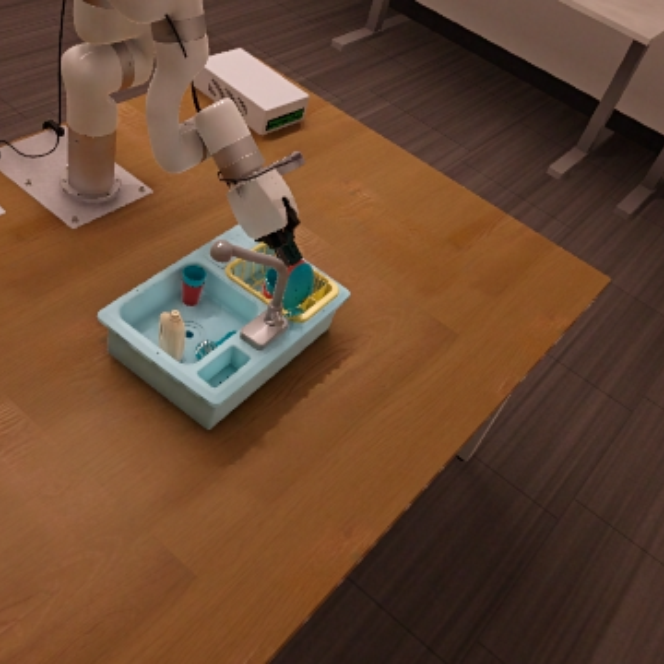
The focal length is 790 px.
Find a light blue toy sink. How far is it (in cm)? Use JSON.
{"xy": [218, 307], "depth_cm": 146.4}
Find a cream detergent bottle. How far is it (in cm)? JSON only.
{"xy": [172, 338], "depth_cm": 131.0}
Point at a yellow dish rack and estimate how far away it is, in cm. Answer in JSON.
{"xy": [308, 305], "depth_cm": 145.0}
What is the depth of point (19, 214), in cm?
158.3
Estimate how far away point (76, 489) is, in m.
1.190
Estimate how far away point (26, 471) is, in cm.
119.4
